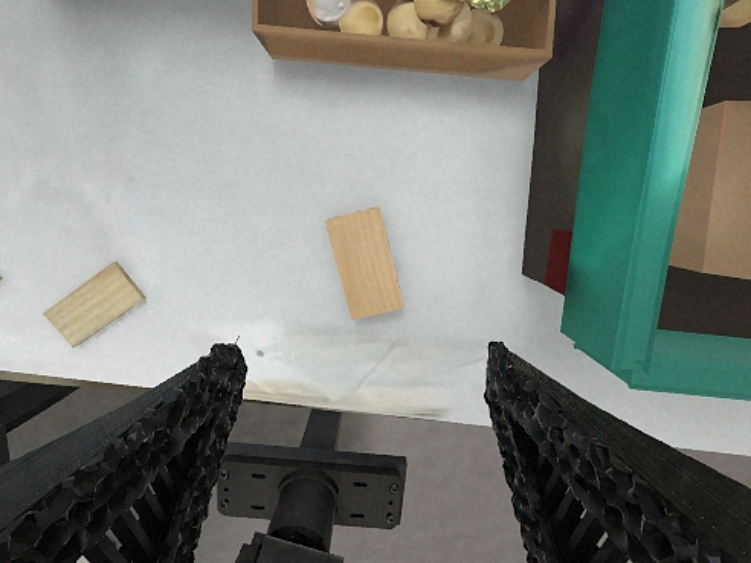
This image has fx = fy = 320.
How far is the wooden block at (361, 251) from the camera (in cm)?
29.9
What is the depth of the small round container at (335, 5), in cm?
26.4
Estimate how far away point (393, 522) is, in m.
0.35
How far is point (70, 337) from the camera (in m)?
0.34
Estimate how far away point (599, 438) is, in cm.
5.4
